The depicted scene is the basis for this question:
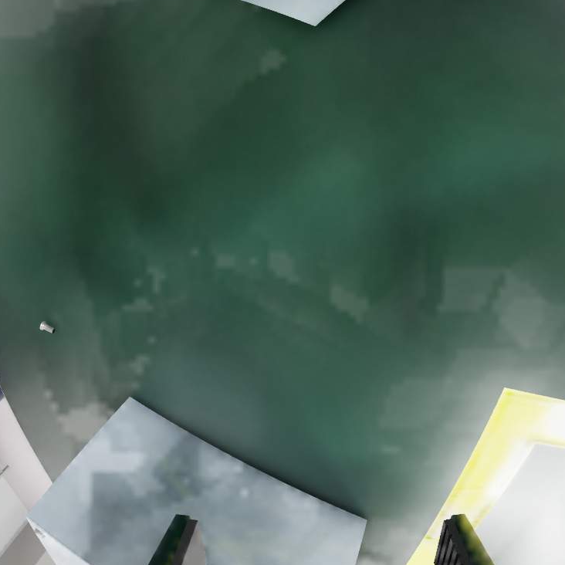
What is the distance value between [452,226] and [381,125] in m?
0.035

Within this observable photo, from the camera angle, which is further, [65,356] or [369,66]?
[65,356]

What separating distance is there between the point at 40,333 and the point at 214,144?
16.7cm

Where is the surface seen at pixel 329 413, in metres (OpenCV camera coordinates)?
(0.018, 0.052, 0.157)

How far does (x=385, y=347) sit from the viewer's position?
134mm

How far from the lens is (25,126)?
150mm

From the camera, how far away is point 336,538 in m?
0.169

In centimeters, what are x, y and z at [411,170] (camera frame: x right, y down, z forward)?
(3.5, -3.1, 10.7)

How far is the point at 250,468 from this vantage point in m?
0.190

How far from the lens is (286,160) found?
11.9 cm

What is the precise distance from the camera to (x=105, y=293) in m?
0.174

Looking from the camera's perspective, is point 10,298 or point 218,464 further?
point 10,298

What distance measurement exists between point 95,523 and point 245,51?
0.186 meters

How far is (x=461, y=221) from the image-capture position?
0.107 metres

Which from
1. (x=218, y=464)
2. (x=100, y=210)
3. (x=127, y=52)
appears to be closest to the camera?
(x=127, y=52)

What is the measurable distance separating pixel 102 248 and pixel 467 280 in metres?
0.141

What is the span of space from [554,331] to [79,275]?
0.636 feet

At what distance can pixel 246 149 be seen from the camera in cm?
12.2

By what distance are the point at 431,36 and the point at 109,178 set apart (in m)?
0.121

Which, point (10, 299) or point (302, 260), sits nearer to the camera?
point (302, 260)

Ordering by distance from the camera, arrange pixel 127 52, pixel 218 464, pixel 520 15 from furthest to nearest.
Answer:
pixel 218 464, pixel 127 52, pixel 520 15

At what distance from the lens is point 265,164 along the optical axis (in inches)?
4.79

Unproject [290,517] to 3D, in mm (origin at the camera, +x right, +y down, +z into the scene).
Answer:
(2, 112, 173)
